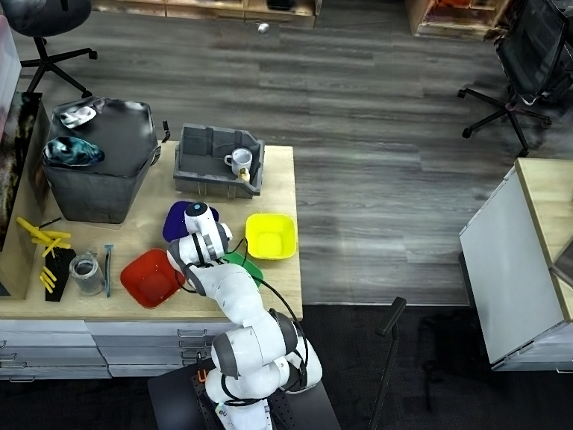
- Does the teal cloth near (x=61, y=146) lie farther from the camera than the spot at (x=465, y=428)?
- No
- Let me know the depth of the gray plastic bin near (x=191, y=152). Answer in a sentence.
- The z-distance from the camera to the gray plastic bin near (x=191, y=152) is 2.29 meters.
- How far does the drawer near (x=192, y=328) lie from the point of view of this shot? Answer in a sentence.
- In camera coordinates, the drawer near (x=192, y=328) has a depth of 2.04 meters.
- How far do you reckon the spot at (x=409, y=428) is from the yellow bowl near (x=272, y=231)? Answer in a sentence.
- The direct distance between the spot at (x=409, y=428) and the yellow bowl near (x=272, y=231) works out to 1.34 meters.
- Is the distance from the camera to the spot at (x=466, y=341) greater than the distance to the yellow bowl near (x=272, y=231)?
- Yes
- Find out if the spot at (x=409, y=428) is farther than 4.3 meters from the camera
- No
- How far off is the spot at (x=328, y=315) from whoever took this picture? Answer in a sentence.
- Seen from the camera, the spot at (x=328, y=315) lies at a depth of 2.96 meters.
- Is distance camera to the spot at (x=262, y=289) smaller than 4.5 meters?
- Yes
